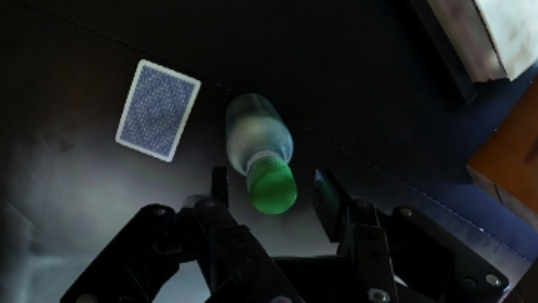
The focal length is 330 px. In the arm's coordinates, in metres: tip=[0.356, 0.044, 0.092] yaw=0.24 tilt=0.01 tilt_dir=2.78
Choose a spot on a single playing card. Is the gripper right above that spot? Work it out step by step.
Single playing card: pixel (162, 115)
Where the gripper would land: (264, 163)
Gap right in the picture ≈ -0.085 m
Gap up in the picture ≈ -0.003 m
Picture right, in the arm's axes = (cos(yaw), sin(yaw)) = (cos(0.24), sin(0.24)) = (0.971, 0.238)
Picture up, in the arm's axes = (-sin(yaw), cos(yaw)) = (-0.238, 0.971)
Move = gap right · picture right + gap up · picture up = -0.085 · (0.971, 0.238) + (-0.003) · (-0.238, 0.971) = (-0.082, -0.023) m
Target = tip + move = (0.356, 0.044) + (-0.082, -0.023) = (0.274, 0.021) m
Length of the move = √((-0.082)² + (-0.023)²) = 0.085 m
Lined up (within 0.02 m)? 0.085 ≥ 0.02, so no
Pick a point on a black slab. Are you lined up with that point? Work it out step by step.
Black slab: pixel (423, 23)
Where the gripper would land: (264, 163)
Gap right in the picture ≈ 0.155 m
Gap up in the picture ≈ 0.107 m
Picture right, in the arm's axes = (cos(yaw), sin(yaw)) = (cos(0.24), sin(0.24)) = (0.971, 0.238)
Picture up, in the arm's axes = (-sin(yaw), cos(yaw)) = (-0.238, 0.971)
Move = gap right · picture right + gap up · picture up = 0.155 · (0.971, 0.238) + 0.107 · (-0.238, 0.971) = (0.125, 0.141) m
Target = tip + move = (0.356, 0.044) + (0.125, 0.141) = (0.481, 0.185) m
Length of the move = √(0.125² + 0.141²) = 0.188 m
Lined up (within 0.02 m)? 0.188 ≥ 0.02, so no
